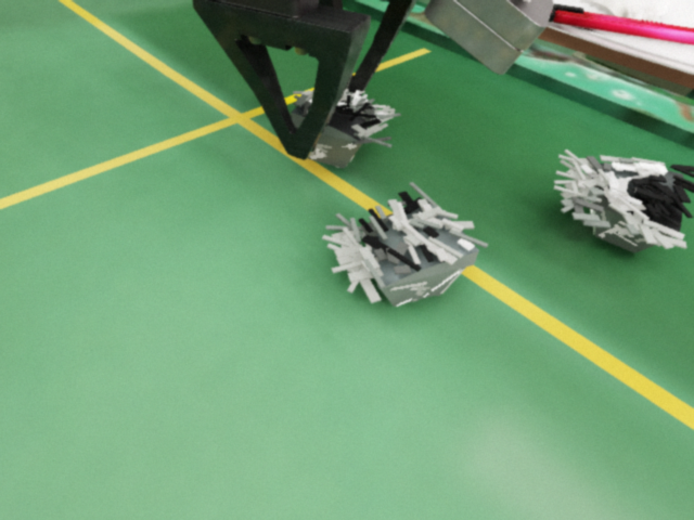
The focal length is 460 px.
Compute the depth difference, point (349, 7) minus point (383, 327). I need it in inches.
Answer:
approximately 10.4 inches
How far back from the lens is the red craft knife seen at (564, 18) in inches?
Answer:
approximately 14.7 inches
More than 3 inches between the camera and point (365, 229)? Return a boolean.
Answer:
true
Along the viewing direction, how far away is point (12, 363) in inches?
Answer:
approximately 6.8 inches
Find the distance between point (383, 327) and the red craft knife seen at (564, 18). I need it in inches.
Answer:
approximately 13.0 inches
